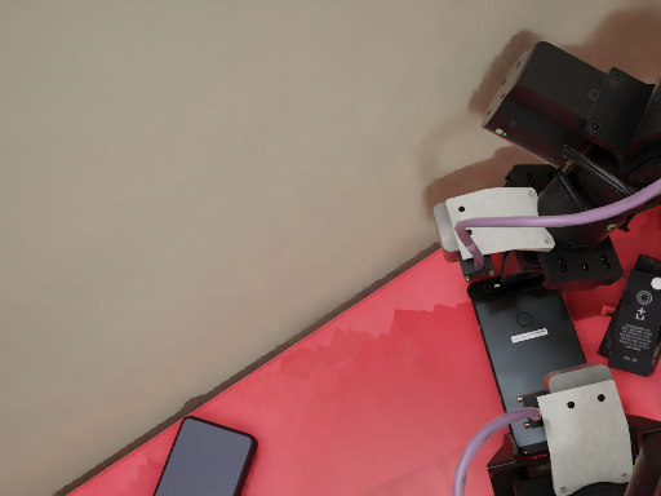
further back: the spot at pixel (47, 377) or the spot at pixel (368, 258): spot at pixel (368, 258)
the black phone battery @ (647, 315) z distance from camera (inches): 24
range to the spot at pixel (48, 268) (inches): 18
